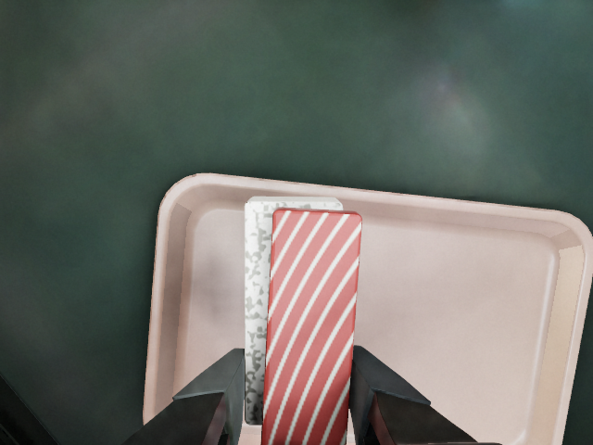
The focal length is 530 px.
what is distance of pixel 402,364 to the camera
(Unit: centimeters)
That's 28.5 centimeters.

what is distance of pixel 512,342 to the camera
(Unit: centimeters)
That's 28.5 centimeters.

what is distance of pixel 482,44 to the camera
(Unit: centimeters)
That's 26.6 centimeters.

